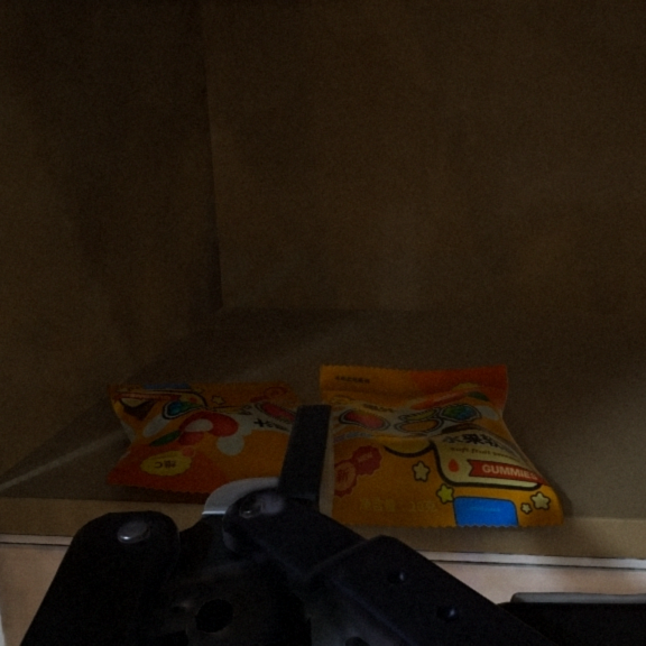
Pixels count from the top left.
To be level with the spot at pixel (37,461), the gripper must still advance 127mm.
The spot at pixel (73,359) lies ahead of the gripper tips, along the gripper axis, by 178mm.
The spot at pixel (37,461) is positioned to the gripper's left.
To line the gripper up with the spot at pixel (37,461) in its own frame, it must move 76mm down.
With respect to the gripper tips, the lateral displacement of the spot at pixel (73,359) is 180mm to the left.
